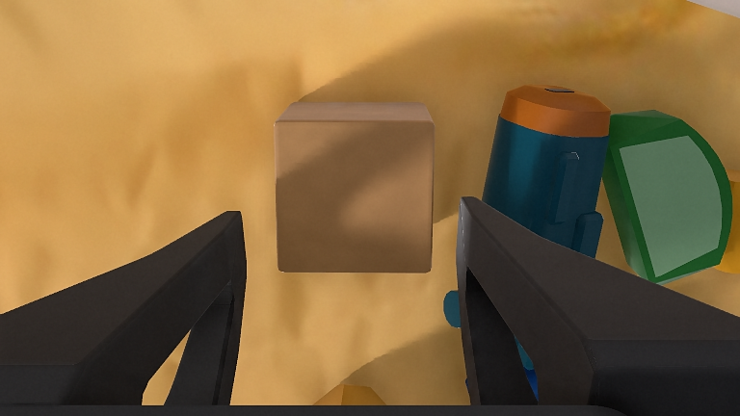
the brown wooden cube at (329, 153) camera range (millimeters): 150
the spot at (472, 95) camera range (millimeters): 178
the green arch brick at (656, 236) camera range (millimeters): 169
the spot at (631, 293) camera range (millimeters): 87
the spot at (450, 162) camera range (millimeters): 182
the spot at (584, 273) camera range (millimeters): 95
